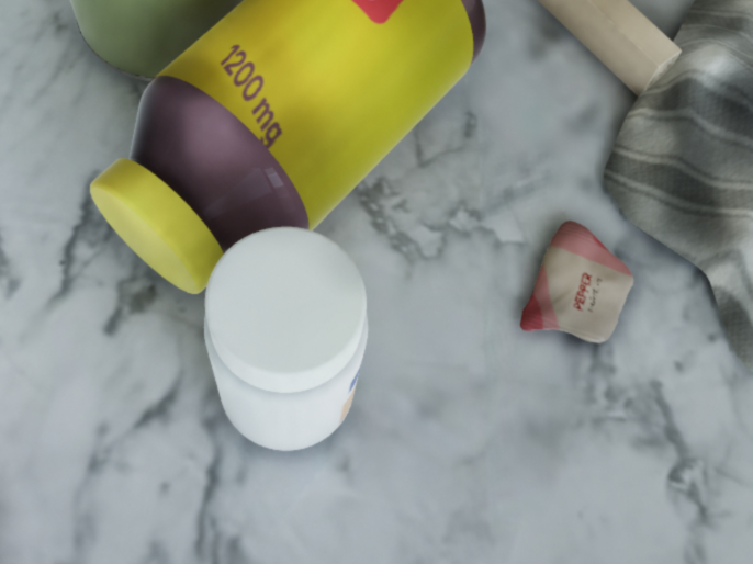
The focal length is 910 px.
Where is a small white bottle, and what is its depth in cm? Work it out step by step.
Position in the image: (300, 353)
Opposite edges: (205, 339), (366, 339)
Size in pixels = 366 - 205 = 161 px
True size: about 4.9 cm
Distance from the camera = focal length * true size / size in pixels = 910 * 4.9 / 161 = 27.7 cm
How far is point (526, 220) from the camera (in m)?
0.38
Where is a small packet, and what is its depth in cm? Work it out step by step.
Position in the image: (572, 266)
Opposite edges: (539, 271), (623, 305)
Size in pixels = sqrt((623 - 539)^2 + (305 - 271)^2) = 91 px
True size: about 3.5 cm
Distance from the camera = focal length * true size / size in pixels = 910 * 3.5 / 91 = 35.0 cm
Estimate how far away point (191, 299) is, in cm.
36.4
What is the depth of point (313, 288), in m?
0.27
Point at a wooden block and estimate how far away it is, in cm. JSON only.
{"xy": [624, 30], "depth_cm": 39.3}
